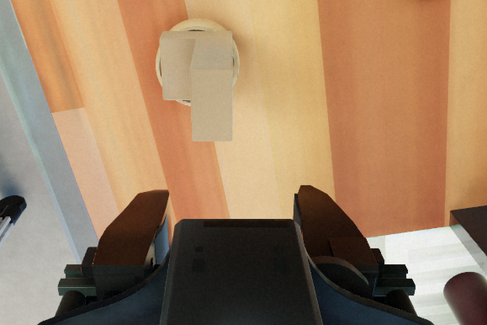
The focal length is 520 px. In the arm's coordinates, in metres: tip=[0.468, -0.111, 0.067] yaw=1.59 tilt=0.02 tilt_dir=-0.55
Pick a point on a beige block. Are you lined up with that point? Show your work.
Beige block: at (193, 61)
Going straight down, the gripper lands at: (230, 117)
Offset right in the picture ≈ -0.014 m
Offset up in the picture ≈ 0.047 m
Picture right, in the arm's axes = (cos(yaw), sin(yaw)) = (cos(1.59), sin(1.59)) = (-0.019, 1.000)
Picture up, in the arm's axes = (-sin(yaw), cos(yaw)) = (-1.000, -0.019)
Move = offset right × picture right + offset up × picture up = -0.014 × (-0.019, 1.000) + 0.047 × (-1.000, -0.019) = (-0.047, -0.015) m
Goal = tip + move = (0.468, -0.111) + (-0.047, -0.015) = (0.421, -0.126) m
Distance to move = √((-0.047)² + (-0.015)²) = 0.049 m
Lined up (within 0.02 m)? 0.049 ≥ 0.02, so no
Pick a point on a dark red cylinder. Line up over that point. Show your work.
Dark red cylinder: at (471, 292)
Going straight down, the gripper lands at: (230, 117)
Offset right in the picture ≈ 0.139 m
Offset up in the picture ≈ -0.099 m
Picture right, in the arm's axes = (cos(yaw), sin(yaw)) = (cos(1.59), sin(1.59)) = (-0.019, 1.000)
Picture up, in the arm's axes = (-sin(yaw), cos(yaw)) = (-1.000, -0.019)
Move = offset right × picture right + offset up × picture up = 0.139 × (-0.019, 1.000) + (-0.099) × (-1.000, -0.019) = (0.096, 0.141) m
Goal = tip + move = (0.468, -0.111) + (0.096, 0.141) = (0.564, 0.030) m
Distance to move = √(0.096² + 0.141²) = 0.171 m
Lined up already (within 0.02 m)? 0.171 ≥ 0.02, so no
